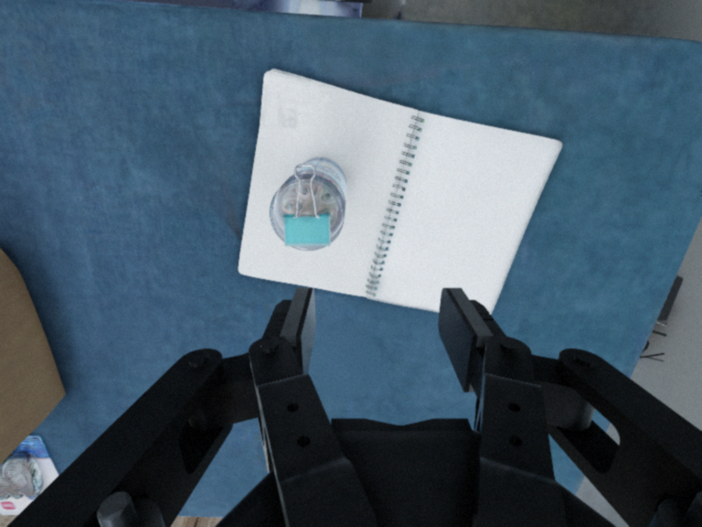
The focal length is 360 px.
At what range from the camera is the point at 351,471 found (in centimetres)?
5.9

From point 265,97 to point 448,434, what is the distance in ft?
1.095

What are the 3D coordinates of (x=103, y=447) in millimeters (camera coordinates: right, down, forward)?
(-50, 37, 71)

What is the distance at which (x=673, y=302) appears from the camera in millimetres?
1244

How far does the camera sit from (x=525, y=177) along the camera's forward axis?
364mm

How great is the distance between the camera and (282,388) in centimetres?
8.0

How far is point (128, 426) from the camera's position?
0.250 ft

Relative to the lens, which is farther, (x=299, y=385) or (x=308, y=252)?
(x=308, y=252)

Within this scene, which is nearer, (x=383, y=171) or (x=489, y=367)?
(x=489, y=367)

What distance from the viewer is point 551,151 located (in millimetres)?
353

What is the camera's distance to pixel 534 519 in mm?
52

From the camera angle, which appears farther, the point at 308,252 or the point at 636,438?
the point at 308,252

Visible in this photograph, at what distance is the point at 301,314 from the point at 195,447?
48 mm

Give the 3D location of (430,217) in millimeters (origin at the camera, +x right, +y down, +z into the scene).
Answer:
(85, -50, 383)

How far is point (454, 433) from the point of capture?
7.6cm

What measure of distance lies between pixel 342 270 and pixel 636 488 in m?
0.337

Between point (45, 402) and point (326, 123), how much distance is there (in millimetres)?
483

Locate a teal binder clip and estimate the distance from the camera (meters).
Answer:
(317, 231), 0.238 meters
